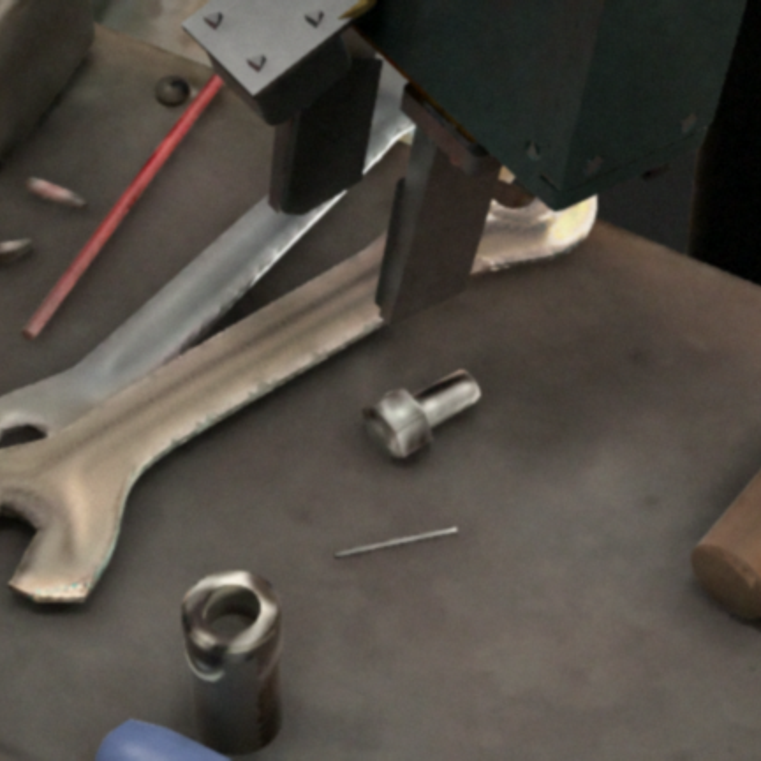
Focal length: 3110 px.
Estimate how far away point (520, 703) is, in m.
0.705
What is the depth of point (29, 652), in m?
0.717
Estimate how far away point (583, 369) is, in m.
0.764
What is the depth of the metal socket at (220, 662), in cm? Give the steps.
Actual size ~ 2.1 cm
Opposite edges: (187, 662), (281, 662)
Size in the image = 281 - 187 = 94 px
Distance = focal length * actual size / size in the image = 3110 * 2.1 / 94 = 69.5 cm
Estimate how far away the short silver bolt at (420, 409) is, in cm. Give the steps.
Actual size ~ 2.9 cm
Opposite edges: (371, 440), (472, 377)
Size in the image = sqrt((472 - 371)**2 + (440 - 377)**2) = 119 px
Distance = focal length * actual size / size in the image = 3110 * 2.9 / 119 = 75.8 cm
